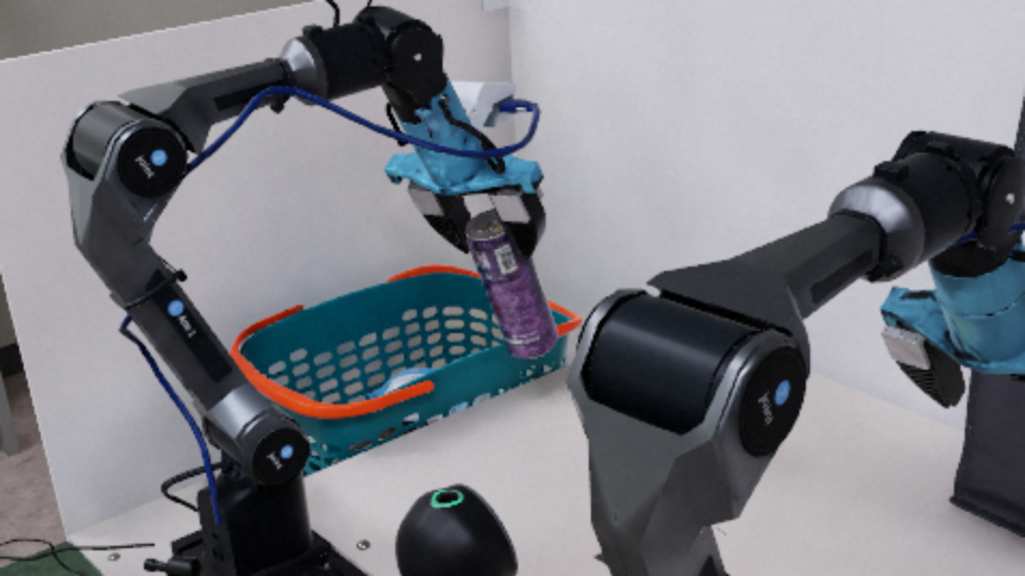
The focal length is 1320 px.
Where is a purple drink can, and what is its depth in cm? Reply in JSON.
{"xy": [518, 278], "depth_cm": 130.7}
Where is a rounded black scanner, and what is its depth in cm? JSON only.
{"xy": [469, 538], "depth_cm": 99.3}
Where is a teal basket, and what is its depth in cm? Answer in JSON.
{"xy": [291, 329], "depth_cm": 157.3}
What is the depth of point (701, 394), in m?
0.589
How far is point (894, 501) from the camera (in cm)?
127.1
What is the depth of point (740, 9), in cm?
142.6
